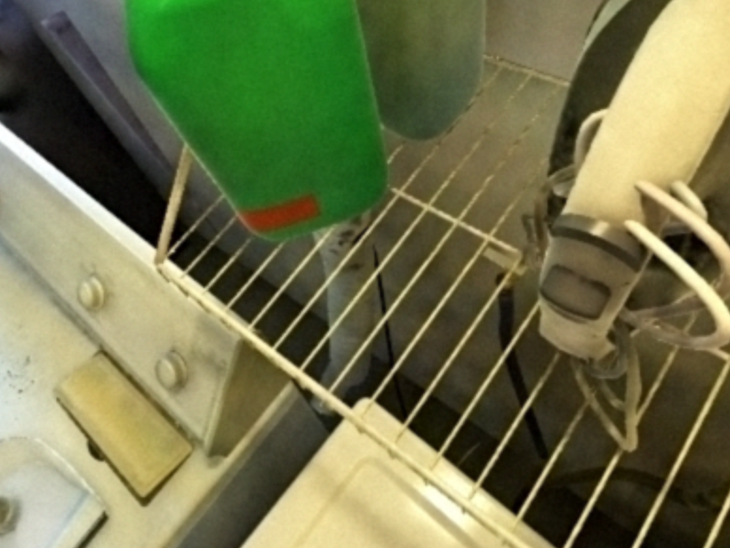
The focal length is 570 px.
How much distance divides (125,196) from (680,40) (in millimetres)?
1740

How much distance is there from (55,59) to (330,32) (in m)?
1.45

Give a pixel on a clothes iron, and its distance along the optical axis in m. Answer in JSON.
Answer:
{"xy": [717, 61], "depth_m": 0.182}

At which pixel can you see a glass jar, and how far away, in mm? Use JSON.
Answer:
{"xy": [0, 505], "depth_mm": 699}

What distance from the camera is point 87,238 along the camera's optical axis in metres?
0.75

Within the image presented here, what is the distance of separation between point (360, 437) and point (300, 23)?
481mm

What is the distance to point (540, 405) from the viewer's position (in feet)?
3.86

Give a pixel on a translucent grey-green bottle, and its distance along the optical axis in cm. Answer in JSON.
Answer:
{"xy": [431, 36], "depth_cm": 36.7}

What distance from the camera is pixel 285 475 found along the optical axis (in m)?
0.92

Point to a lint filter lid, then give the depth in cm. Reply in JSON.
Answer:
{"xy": [126, 417], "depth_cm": 76.1}

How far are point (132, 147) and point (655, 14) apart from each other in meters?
1.69

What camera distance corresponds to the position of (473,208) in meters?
0.72

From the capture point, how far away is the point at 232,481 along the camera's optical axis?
0.76 meters

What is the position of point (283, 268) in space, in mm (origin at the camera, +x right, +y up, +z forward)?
(-249, 22, 1644)

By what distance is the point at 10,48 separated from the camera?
50.41 inches

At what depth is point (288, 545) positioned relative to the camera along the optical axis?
0.60 m

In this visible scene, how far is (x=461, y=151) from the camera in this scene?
63.8cm

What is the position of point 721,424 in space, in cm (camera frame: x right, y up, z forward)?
(43.3, -18.0, 79.1)
